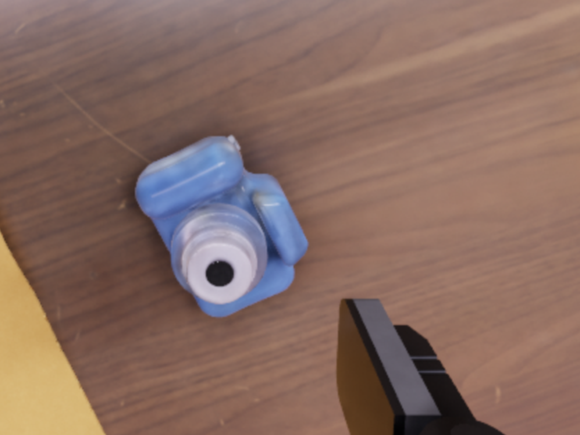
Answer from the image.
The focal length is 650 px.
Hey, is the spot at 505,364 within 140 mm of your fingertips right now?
No

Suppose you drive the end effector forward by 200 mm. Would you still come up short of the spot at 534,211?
No

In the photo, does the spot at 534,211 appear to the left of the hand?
No

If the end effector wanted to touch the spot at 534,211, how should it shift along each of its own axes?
174 mm right; 40 mm down; 171 mm forward

